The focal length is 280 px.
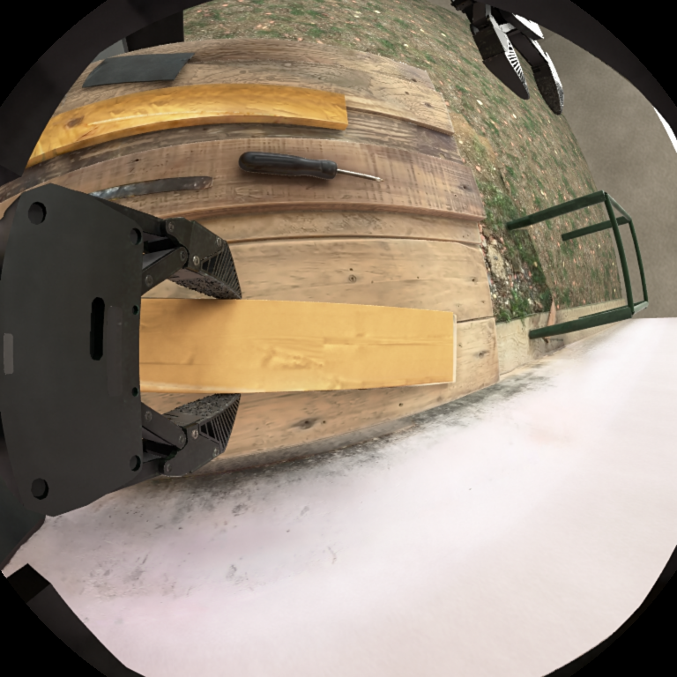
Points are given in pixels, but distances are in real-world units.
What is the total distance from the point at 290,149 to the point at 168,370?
22.6 centimetres

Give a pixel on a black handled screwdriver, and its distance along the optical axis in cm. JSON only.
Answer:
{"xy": [257, 162], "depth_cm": 20.3}

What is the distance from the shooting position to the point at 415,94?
0.293 m

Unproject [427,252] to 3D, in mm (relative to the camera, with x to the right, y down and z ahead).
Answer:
(102, -98, 300)

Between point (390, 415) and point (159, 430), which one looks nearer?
point (159, 430)

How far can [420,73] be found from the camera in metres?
0.316

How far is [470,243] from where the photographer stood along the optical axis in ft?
1.064

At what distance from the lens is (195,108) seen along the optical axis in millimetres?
196

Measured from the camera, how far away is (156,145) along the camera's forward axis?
0.654 feet

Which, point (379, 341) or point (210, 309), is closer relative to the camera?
point (210, 309)

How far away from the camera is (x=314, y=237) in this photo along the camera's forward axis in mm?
264

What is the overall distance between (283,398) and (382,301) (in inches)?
5.25

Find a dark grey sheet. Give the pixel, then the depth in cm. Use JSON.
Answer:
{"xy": [165, 69], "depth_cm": 17.8}

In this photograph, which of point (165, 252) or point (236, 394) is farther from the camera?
point (236, 394)

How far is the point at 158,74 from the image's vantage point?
0.177 meters

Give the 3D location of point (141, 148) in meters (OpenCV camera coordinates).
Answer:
(-0.203, -0.195, 0.194)

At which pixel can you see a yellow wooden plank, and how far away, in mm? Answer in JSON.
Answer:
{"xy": [207, 109], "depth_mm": 201}

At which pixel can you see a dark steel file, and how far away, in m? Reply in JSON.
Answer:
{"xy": [152, 183], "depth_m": 0.184}

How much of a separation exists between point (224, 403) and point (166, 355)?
2.00 inches

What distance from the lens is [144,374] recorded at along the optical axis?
0.155 meters

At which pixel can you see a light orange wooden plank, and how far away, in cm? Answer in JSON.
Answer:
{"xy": [179, 355], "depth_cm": 16.4}

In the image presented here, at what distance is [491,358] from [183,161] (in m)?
0.413
